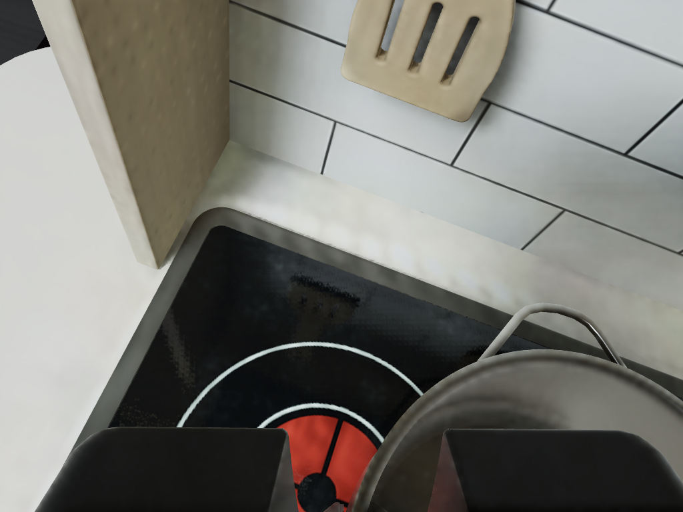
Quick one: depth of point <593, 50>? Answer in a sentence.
It's about 15.8 centimetres away.

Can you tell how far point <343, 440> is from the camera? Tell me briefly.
20.0 centimetres or so.

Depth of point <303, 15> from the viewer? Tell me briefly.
Roughly 18.0 centimetres from the viewpoint.

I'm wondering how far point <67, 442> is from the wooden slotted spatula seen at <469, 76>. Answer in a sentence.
They're about 17.6 centimetres apart.

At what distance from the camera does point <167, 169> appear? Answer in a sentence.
The camera is 18.7 centimetres from point <167, 169>.

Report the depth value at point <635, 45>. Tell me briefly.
Looks like 15.3 centimetres.

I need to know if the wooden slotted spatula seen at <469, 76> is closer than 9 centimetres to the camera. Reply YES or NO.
NO

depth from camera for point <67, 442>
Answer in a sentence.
The camera is 18.8 centimetres from point <67, 442>.

